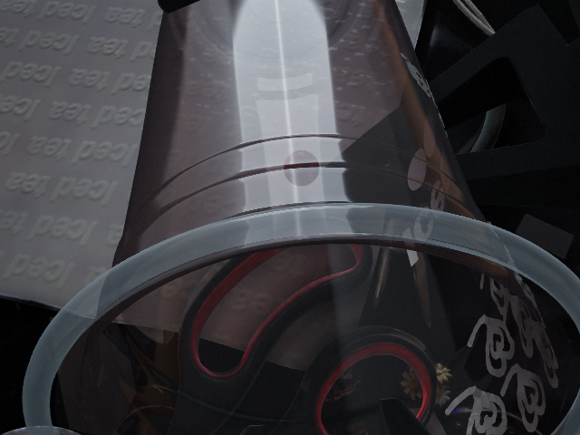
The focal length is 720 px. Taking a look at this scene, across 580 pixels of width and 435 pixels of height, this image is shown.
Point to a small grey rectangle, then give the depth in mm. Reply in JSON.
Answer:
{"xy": [542, 239], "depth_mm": 278}

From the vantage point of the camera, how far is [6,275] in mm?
261

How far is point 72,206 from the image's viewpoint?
0.27 m

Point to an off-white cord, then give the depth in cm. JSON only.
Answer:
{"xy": [474, 11], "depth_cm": 32.6}

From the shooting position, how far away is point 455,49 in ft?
1.07

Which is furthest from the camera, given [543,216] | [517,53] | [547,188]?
[543,216]

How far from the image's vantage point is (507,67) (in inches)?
7.80

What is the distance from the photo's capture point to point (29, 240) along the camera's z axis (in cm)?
26.5

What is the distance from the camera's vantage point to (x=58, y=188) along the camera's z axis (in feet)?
0.90

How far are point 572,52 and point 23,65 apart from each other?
211 mm

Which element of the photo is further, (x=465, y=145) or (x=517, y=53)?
(x=465, y=145)

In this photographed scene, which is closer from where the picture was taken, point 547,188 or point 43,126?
point 547,188

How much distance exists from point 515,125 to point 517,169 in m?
0.15

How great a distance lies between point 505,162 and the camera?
171 mm

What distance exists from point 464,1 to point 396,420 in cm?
27.4

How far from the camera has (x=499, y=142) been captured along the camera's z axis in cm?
30.3

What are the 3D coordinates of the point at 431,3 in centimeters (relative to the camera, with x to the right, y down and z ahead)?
(6.7, -10.2, 34.1)

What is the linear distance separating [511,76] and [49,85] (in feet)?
0.59

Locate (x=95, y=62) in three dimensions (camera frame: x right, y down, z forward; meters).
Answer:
(-0.080, -0.064, 0.298)
